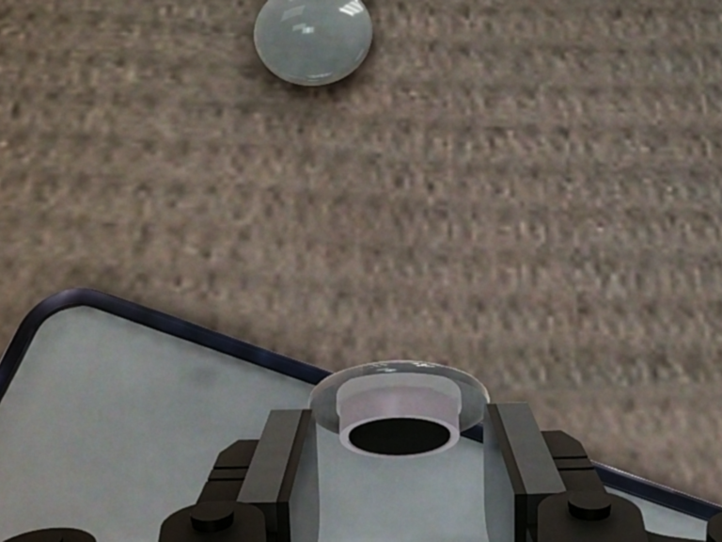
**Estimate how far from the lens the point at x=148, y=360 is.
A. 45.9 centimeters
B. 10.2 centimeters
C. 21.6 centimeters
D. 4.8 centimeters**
C. 21.6 centimeters

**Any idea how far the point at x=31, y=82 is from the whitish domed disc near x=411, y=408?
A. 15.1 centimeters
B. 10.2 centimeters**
A. 15.1 centimeters

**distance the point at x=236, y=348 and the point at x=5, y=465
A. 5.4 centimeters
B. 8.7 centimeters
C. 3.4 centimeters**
A. 5.4 centimeters

